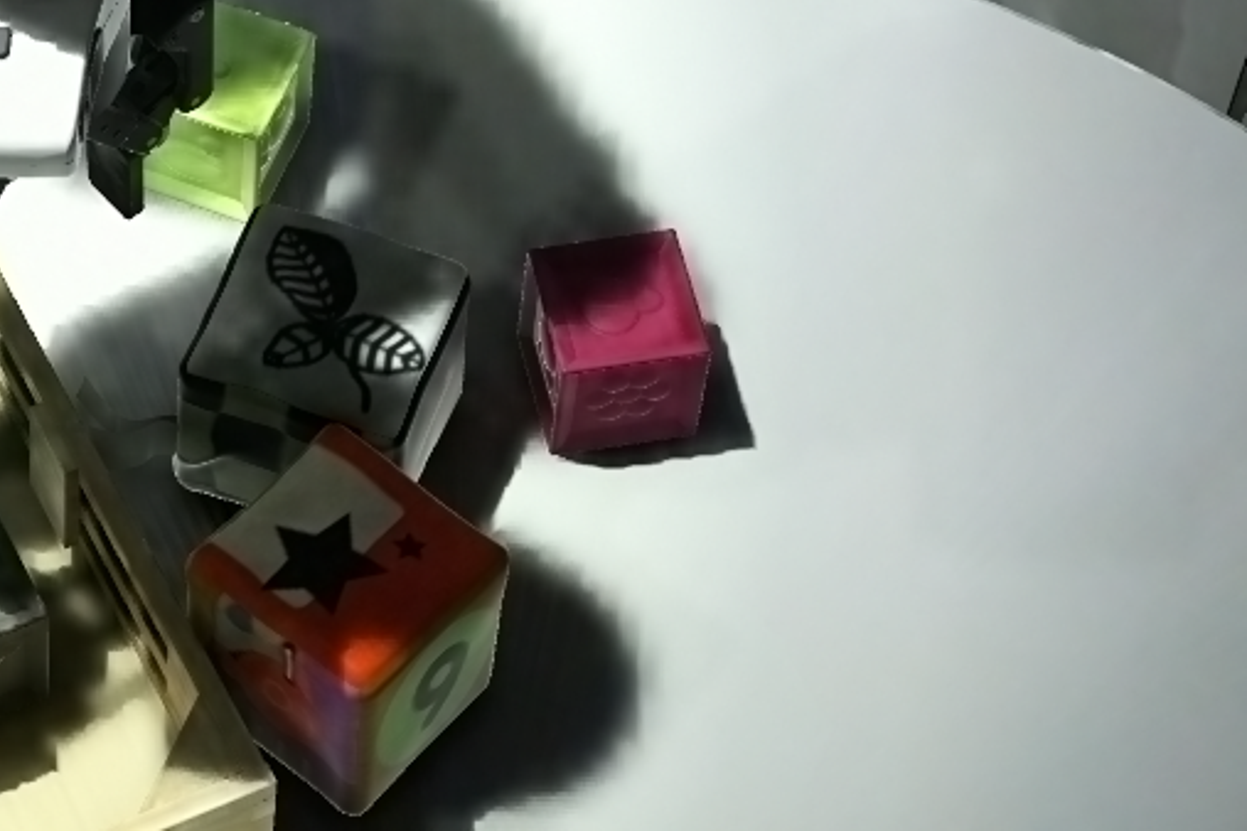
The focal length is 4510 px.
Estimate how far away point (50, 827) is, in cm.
148.0
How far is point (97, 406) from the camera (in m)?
1.533
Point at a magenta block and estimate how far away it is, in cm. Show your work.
Location: (593, 301)
Edges: (598, 238), (629, 444)
Size in pixels = sqrt((629 - 598)^2 + (444 - 238)^2) = 208 px
Actual size: about 7.5 cm
Depth = focal length * actual size / size in pixels = 4510 * 7.5 / 208 = 162.6 cm
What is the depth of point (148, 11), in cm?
139.6
